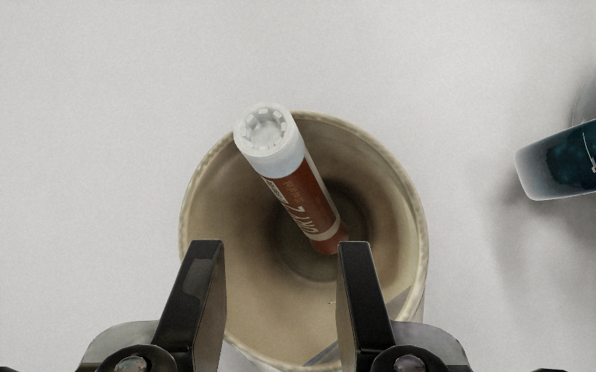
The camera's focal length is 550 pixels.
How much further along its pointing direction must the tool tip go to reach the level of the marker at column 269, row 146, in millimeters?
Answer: 45 millimeters
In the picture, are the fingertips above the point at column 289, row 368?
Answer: Yes
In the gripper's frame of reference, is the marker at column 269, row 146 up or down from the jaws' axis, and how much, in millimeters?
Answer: Up: 15 millimeters
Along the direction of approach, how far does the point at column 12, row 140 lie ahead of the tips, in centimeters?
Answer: 17.1 centimeters
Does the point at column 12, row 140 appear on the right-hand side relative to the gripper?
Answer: No
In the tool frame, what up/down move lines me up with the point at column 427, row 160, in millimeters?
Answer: Down: 28 millimeters
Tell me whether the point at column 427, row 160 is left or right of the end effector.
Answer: Right
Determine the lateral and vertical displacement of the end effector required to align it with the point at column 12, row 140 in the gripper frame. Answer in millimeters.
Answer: Left: 150 millimeters, then down: 27 millimeters
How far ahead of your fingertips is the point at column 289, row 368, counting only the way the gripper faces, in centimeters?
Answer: 2.6 centimeters
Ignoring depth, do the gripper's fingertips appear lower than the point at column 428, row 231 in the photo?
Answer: Yes
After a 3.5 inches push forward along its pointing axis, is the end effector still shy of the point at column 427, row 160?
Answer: Yes
